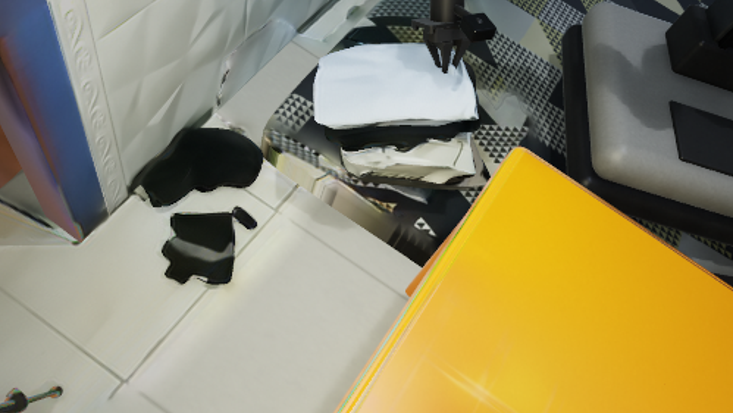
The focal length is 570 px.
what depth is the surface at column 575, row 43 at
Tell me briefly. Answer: Looks like 130.4 cm.
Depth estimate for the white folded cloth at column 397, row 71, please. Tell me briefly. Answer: Somewhere near 97.6 cm.
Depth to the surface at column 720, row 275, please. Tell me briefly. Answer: Somewhere near 117.3 cm.
